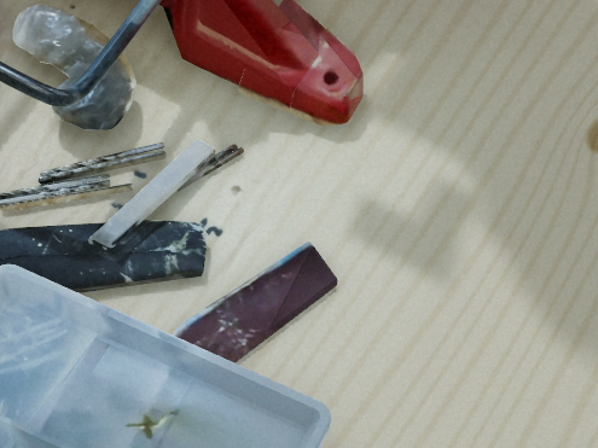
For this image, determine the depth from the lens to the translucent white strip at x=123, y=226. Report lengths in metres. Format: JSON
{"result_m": 1.48}
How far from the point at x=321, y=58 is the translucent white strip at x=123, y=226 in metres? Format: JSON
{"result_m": 0.16}
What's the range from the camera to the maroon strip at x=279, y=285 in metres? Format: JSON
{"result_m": 1.48}
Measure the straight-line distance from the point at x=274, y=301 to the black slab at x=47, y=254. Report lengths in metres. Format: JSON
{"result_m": 0.13}
